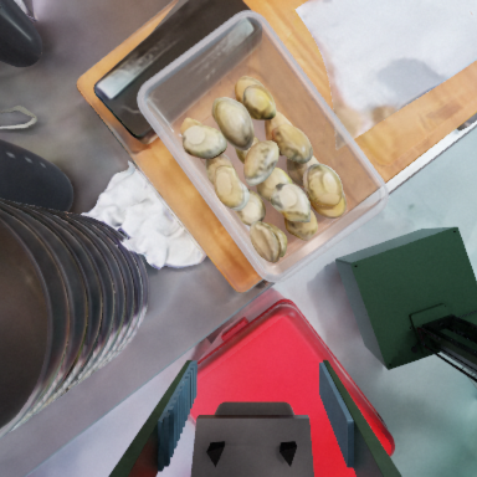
Relative to the jaws, the side-to-side position of the white cloth at pixel [128, 195] is 19.5 centimeters left.
The remaining forward travel before the fingers are even with the white cloth at pixel [128, 195] is 16.0 centimeters.
The separation between the fingertips and the surface at [219, 189] measures 19.3 centimeters.
Seen from the hand camera, aiming at the shellfish at pixel [261, 168] calls for a shift up.
From where the picture was taken, the wooden cutting board at pixel [446, 106] is about 27.5 centimeters away.
The up/down offset of the white cloth at pixel [128, 195] from the tool axis, in the tool frame, is 16.1 centimeters up.
The remaining forward travel before the fingers are even with the shellfish at pixel [261, 168] is 9.6 centimeters.
